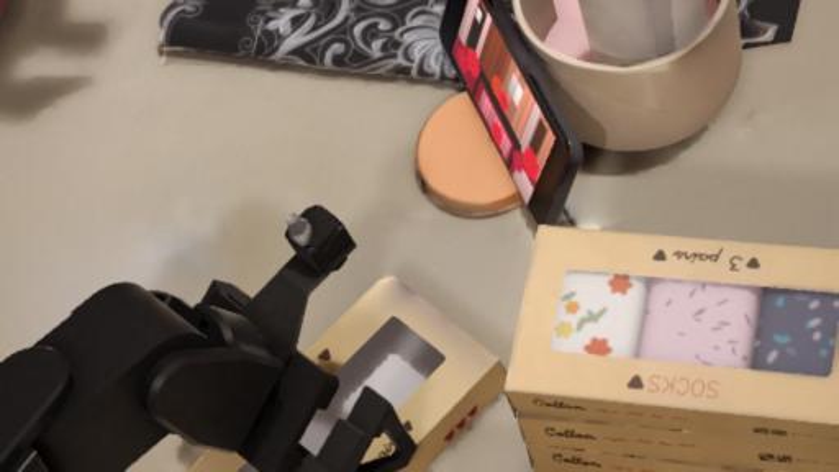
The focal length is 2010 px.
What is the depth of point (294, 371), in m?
1.08
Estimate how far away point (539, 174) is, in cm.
121.7
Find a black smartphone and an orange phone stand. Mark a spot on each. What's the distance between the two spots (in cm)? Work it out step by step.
Black smartphone: at (507, 87), depth: about 123.8 cm
Orange phone stand: at (453, 169), depth: about 127.3 cm
Difference across the image: about 5.9 cm
Depth difference = 127.3 - 123.8 = 3.5 cm
Straight-line distance = sqrt(difference across the image^2 + depth difference^2) = sqrt(5.9^2 + 3.5^2) = 6.9 cm
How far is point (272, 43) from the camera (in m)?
1.35
